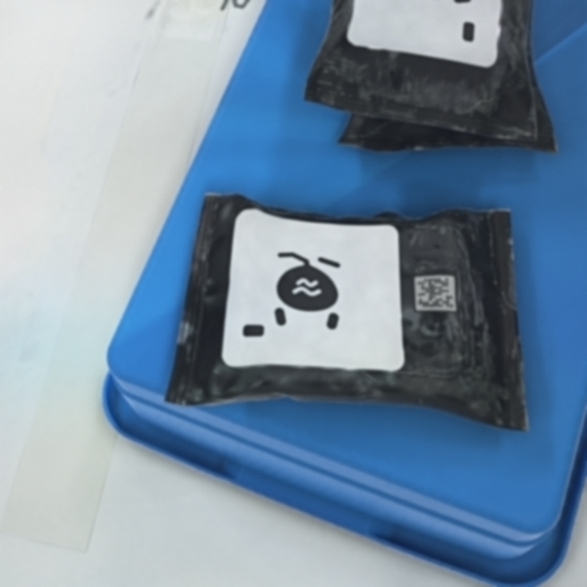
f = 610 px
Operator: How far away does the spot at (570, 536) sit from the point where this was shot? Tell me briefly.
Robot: The depth of the spot at (570, 536) is 281 mm.
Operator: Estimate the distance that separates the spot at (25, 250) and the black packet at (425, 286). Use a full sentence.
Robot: Taking depth into account, the spot at (25, 250) and the black packet at (425, 286) are 255 mm apart.
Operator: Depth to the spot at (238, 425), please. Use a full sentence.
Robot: From the lens, the spot at (238, 425) is about 249 mm away.
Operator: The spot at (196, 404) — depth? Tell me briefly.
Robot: The depth of the spot at (196, 404) is 220 mm.
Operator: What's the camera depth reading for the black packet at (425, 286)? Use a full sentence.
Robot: Seen from the camera, the black packet at (425, 286) lies at a depth of 222 mm.
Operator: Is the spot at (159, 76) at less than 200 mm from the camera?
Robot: no
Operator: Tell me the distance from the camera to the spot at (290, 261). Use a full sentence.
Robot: Relative to the camera, the spot at (290, 261) sits at a depth of 229 mm.
